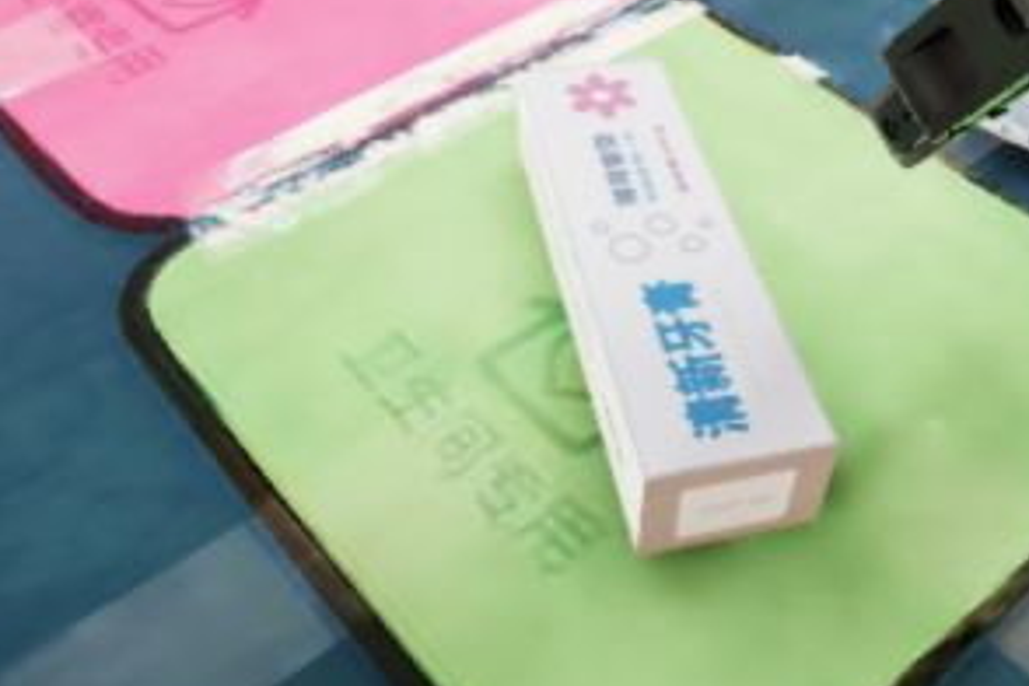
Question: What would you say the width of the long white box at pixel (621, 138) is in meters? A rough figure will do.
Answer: Around 0.07 meters.

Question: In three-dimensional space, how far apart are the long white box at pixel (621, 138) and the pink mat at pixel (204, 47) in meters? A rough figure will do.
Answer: Around 0.22 meters.

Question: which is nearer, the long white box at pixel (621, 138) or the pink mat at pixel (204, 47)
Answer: The long white box.

